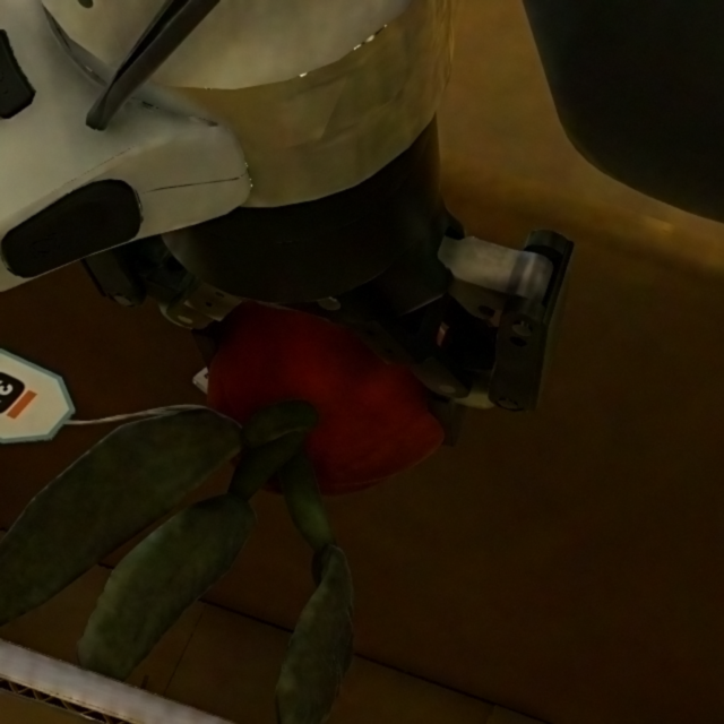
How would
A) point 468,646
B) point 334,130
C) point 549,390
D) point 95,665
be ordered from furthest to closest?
point 468,646 > point 549,390 > point 95,665 > point 334,130

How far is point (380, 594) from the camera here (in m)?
0.76

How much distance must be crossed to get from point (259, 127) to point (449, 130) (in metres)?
0.21

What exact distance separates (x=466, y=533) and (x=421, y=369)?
0.599ft

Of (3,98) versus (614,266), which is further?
(614,266)

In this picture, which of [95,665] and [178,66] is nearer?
[178,66]

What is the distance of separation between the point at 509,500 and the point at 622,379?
0.08m

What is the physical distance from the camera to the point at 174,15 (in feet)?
1.16

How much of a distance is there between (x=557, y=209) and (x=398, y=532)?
0.18 meters

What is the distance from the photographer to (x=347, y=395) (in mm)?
559

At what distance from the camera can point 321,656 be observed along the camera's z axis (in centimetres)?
51.1

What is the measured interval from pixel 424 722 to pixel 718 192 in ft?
1.62

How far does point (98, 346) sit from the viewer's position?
0.72 meters

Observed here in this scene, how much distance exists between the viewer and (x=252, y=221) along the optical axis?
17.56 inches

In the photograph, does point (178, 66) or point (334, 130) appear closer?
point (178, 66)

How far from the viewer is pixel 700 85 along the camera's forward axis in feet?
0.97

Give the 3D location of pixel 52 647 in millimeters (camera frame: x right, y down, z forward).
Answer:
(-124, 114, 785)

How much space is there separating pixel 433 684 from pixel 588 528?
0.429 ft

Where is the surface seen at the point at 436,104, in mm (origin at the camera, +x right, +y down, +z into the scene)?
(16, -57, 435)

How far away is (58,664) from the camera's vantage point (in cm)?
45.5

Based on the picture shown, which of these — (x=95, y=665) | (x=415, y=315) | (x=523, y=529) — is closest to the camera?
(x=95, y=665)

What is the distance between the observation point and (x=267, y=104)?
0.39 meters

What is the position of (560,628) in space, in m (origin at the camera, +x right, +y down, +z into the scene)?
(0.074, 0.100, 0.737)
